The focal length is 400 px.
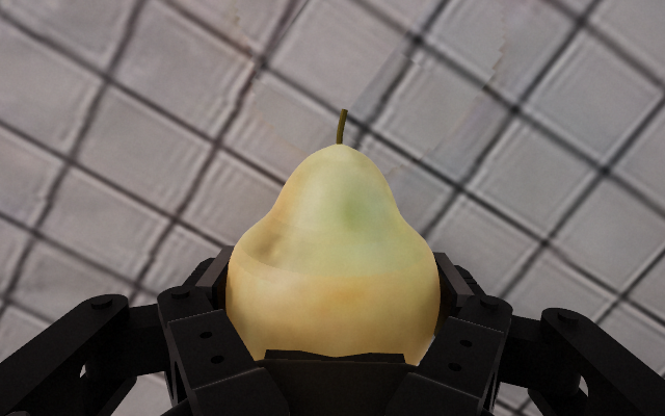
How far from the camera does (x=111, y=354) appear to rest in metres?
0.101

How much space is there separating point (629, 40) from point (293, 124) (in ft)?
0.438

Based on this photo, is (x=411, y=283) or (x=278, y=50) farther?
(x=278, y=50)

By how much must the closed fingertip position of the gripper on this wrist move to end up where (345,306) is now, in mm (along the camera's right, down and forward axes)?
(3, 1, -50)

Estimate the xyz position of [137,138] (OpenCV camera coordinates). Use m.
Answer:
(-0.080, -0.028, 0.162)

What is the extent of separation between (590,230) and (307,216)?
0.133m

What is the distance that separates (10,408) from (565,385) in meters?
0.120

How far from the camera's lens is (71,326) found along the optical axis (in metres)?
0.093

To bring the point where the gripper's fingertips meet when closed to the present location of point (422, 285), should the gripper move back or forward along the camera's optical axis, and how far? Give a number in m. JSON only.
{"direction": "back", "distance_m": 0.039}

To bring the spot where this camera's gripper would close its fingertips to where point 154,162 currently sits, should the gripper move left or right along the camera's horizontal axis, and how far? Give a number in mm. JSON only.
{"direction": "left", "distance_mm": 75}

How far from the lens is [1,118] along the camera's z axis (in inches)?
6.31

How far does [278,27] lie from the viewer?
0.496ft

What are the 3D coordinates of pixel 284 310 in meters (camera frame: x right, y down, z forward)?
(-0.013, 0.028, 0.107)

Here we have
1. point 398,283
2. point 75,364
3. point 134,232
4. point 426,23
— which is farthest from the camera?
point 134,232

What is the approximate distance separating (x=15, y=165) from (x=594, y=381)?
0.212m

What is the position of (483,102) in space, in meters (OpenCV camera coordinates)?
(0.060, -0.042, 0.158)

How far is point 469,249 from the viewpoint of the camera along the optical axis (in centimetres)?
17.5

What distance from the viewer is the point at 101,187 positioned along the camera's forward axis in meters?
0.168

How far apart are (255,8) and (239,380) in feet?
0.439

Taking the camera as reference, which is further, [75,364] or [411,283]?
[411,283]

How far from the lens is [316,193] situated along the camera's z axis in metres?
0.116

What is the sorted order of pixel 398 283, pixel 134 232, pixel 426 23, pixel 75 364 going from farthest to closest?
pixel 134 232
pixel 426 23
pixel 398 283
pixel 75 364

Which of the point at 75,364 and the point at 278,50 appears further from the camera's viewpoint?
the point at 278,50

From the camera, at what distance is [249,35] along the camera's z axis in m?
0.152

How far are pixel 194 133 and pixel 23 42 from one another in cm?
7.2

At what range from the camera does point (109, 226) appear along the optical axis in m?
0.173

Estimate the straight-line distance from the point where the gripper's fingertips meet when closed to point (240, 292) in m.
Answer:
0.048
